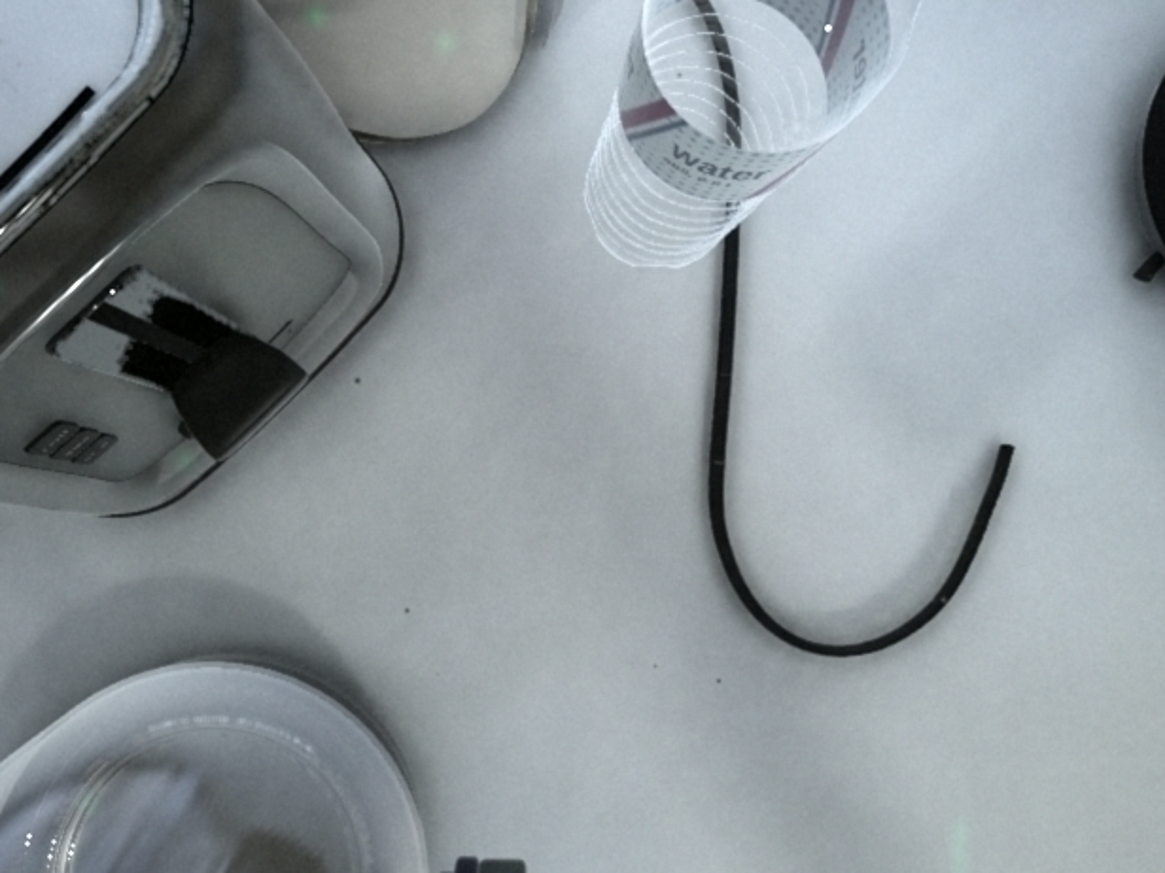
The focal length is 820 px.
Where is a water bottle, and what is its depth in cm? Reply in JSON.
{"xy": [780, 82], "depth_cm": 17.9}
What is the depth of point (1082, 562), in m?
0.341
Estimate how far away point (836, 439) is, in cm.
34.0
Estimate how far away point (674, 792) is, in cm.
33.1
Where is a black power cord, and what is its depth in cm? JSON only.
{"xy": [852, 650], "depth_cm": 32.2}
